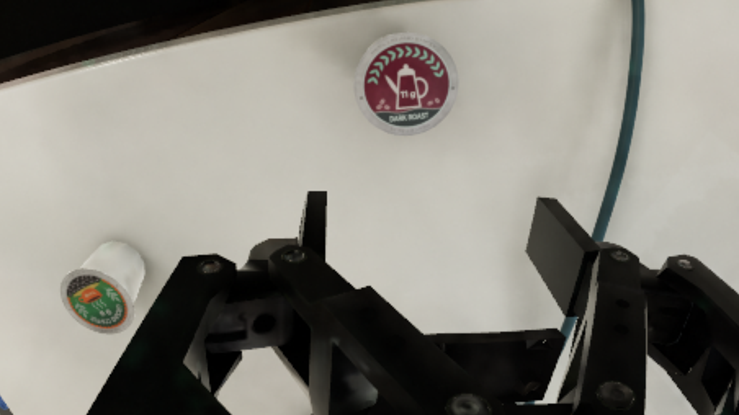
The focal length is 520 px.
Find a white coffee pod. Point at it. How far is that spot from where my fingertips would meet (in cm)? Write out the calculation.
Where the fingertips would meet: pixel (427, 213), depth ~ 17.0 cm
White coffee pod: pixel (393, 82), depth ~ 24.2 cm
Ahead = object depth - fingertip depth = 24.2 - 17.0 = 7.2 cm
Right of the fingertips ~ -0.3 cm
Down from the fingertips ~ -5.2 cm
Straight-line distance = sqrt(ahead**2 + right**2 + down**2) = sqrt(7.2**2 + (-0.3)**2 + (-5.2)**2) = 8.9 cm
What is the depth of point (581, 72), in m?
0.286
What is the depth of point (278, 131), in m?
0.300
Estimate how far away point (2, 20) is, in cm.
110.3
